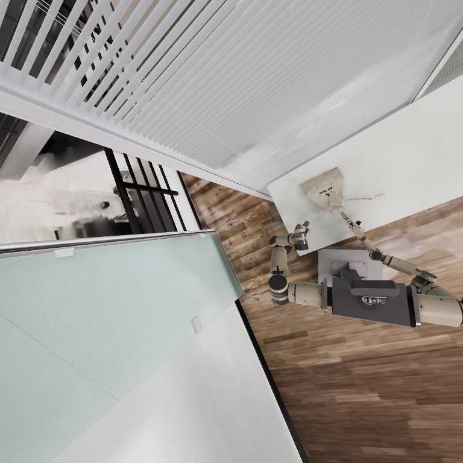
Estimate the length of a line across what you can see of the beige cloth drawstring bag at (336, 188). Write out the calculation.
Actual size ≈ 26.9 cm
Edges: (328, 170), (343, 205)
Size in pixels = √((343 − 328)² + (205 − 170)²) = 38 px
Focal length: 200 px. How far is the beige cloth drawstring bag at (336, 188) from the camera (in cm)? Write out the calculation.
Distance from the camera = focal length × actual size / size in pixels = 200 × 26.9 / 38 = 141.6 cm
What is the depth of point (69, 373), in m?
0.936
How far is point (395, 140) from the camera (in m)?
1.210
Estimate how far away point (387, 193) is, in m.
1.241
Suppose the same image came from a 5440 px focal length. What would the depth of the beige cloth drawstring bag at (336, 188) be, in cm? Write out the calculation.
Distance from the camera = focal length × actual size / size in pixels = 5440 × 26.9 / 38 = 3850.9 cm
